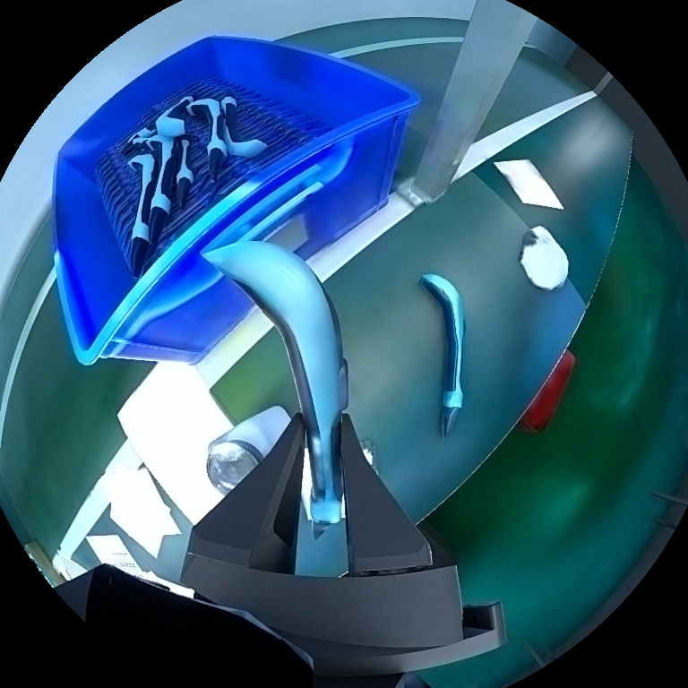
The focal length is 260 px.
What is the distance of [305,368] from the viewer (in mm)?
100

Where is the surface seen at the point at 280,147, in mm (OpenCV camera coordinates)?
(-71, -221, 230)

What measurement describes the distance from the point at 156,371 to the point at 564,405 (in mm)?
1659

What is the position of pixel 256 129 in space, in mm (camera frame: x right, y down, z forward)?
(-112, -275, 244)

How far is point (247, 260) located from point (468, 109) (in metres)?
0.250

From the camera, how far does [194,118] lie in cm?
24.3

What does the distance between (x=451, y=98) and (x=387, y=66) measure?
50.4 centimetres

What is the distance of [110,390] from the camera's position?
0.975 feet

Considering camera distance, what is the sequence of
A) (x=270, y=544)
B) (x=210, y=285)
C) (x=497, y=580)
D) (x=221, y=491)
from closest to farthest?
(x=270, y=544), (x=221, y=491), (x=210, y=285), (x=497, y=580)

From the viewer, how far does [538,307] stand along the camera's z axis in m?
0.312

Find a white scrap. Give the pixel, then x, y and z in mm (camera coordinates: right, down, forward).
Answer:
(528, 182), at (344, -300, 335)

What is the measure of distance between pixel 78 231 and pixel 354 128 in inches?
13.36

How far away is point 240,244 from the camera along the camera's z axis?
0.085 m

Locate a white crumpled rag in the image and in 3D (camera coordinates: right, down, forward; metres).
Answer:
(554,271), at (0.324, -0.111, 0.302)

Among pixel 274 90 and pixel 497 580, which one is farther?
pixel 497 580

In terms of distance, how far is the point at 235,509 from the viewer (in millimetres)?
60

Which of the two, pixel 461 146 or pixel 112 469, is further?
pixel 112 469

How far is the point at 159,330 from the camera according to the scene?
7.28 inches

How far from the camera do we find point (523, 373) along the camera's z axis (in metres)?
0.302
